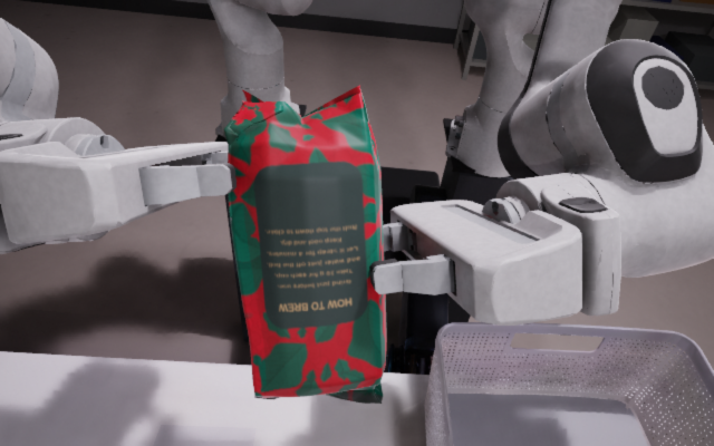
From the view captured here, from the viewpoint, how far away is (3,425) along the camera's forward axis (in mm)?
504

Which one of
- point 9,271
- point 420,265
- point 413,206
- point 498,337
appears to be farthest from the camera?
point 9,271

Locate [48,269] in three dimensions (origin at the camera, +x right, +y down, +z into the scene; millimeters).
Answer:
(-1022, 153, 1599)

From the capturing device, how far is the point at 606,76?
0.34 meters

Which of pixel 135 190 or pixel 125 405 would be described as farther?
pixel 125 405

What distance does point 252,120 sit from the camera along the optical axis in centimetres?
29.6

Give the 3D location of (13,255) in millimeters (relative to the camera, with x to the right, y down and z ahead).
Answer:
(-1156, 111, 1627)

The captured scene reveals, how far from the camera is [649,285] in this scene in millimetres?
1779

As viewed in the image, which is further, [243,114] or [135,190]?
[243,114]

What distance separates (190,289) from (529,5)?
1287mm

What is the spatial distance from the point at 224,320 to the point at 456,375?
1107mm

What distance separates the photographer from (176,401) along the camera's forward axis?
0.54 metres

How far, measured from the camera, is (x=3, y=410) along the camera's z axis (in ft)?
1.69

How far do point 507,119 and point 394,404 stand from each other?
33.8 centimetres

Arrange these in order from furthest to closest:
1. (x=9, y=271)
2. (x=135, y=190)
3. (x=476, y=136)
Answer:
(x=9, y=271)
(x=476, y=136)
(x=135, y=190)

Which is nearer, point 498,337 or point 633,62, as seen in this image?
point 633,62

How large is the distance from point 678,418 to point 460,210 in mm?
349

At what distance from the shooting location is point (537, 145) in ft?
1.36

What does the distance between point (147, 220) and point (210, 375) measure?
1395mm

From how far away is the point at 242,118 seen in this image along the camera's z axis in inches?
11.72

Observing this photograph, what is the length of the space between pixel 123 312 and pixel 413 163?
1340 mm

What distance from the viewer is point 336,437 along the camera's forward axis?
1.719ft

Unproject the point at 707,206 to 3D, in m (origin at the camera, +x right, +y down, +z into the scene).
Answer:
(0.248, -0.011, 0.342)
